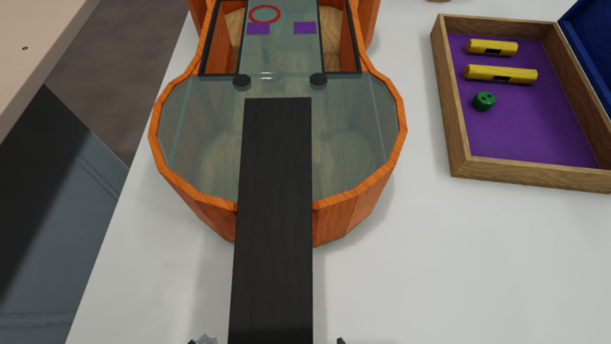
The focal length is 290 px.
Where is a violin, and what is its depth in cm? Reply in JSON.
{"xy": [283, 158], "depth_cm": 12.6}
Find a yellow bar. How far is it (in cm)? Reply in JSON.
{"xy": [471, 45], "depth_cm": 25.1}
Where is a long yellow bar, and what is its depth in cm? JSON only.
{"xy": [512, 74], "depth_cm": 23.1}
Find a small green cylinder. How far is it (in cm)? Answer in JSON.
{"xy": [481, 100], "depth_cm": 21.7}
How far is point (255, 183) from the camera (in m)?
0.12
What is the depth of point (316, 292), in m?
0.16
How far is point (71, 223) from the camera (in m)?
0.52
